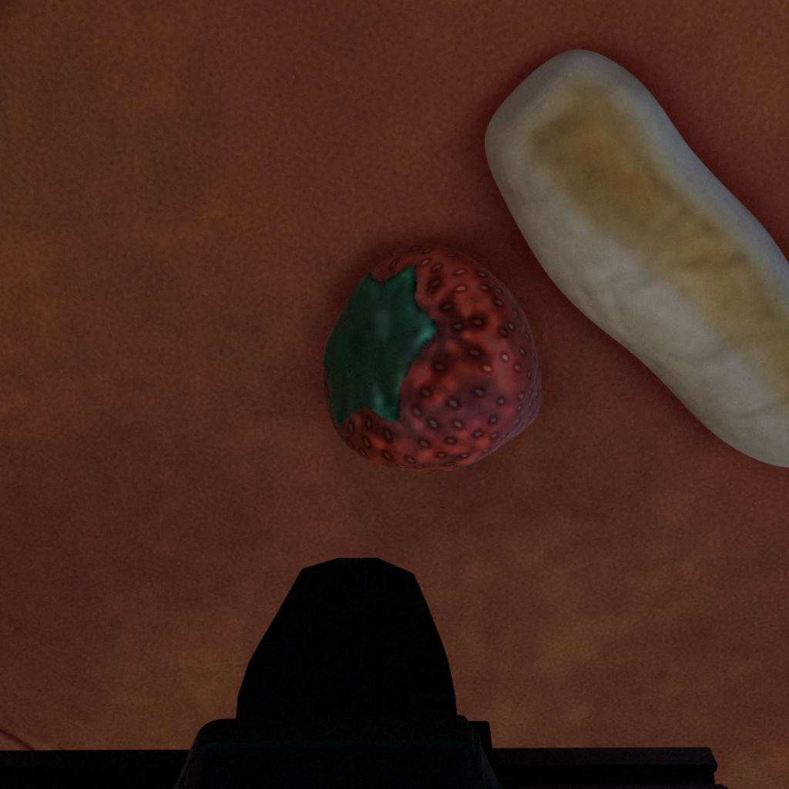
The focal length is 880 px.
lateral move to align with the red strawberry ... 1 centimetre right
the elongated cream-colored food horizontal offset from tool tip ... 4 centimetres right
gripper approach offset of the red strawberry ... 1 centimetre
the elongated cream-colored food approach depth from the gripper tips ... 2 centimetres
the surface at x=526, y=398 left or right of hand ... right
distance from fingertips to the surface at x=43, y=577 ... 9 centimetres
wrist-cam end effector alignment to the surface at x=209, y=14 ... 3 centimetres left, 10 centimetres up
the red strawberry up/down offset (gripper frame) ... 5 centimetres up
